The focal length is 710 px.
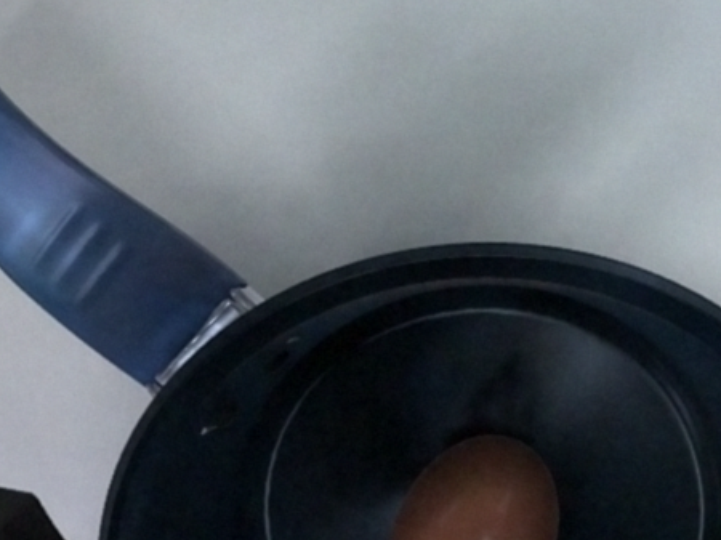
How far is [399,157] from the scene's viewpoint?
0.730 feet

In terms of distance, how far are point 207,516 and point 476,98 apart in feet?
0.49

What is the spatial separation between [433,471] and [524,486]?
25 mm

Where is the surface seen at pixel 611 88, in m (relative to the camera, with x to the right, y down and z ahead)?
(0.079, -0.057, 0.212)

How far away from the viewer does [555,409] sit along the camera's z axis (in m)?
0.21

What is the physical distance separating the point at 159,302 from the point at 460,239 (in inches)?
3.90

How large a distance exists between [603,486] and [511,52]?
0.14 meters

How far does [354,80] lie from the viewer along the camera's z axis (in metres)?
0.23

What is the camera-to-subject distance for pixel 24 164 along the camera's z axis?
14.3 cm

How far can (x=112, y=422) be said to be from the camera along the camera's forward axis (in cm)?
23.8

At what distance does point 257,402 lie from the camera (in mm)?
206

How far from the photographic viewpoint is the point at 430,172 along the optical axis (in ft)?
0.72

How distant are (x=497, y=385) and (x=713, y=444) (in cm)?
7.1

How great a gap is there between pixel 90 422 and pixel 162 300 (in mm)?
107

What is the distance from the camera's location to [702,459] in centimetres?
20.1

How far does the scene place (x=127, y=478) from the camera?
0.486 ft

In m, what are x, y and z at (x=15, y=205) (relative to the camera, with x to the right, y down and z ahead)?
(-0.076, -0.012, 0.145)

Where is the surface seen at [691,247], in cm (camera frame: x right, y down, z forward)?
(10.3, -0.6, 20.7)
